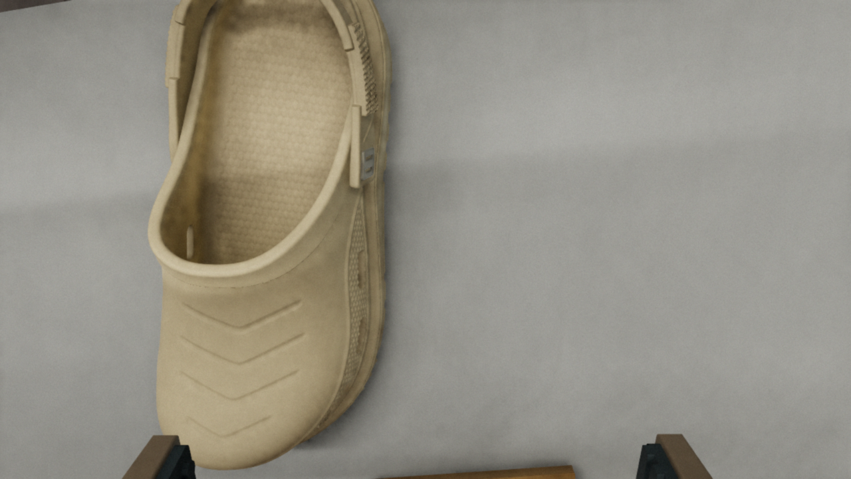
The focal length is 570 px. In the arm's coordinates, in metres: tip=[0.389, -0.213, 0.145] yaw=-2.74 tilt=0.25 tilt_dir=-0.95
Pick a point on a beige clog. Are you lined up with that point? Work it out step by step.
Beige clog: pixel (286, 268)
Where the gripper would land: (445, 244)
Offset right in the picture ≈ -0.065 m
Offset up in the picture ≈ 0.005 m (measured parallel to the ground, though from here the point appears below the landing spot)
Picture right, in the arm's axes = (cos(yaw), sin(yaw)) = (cos(-2.74), sin(-2.74)) = (-0.920, -0.391)
Picture up, in the arm's axes = (-sin(yaw), cos(yaw)) = (0.391, -0.920)
Move = offset right × picture right + offset up × picture up = -0.065 × (-0.920, -0.391) + 0.005 × (0.391, -0.920) = (0.062, 0.021) m
Target = tip + move = (0.389, -0.213) + (0.062, 0.021) = (0.451, -0.192) m
Distance to move = √(0.062² + 0.021²) = 0.065 m
Lined up (within 0.02 m)? 0.065 ≥ 0.02, so no
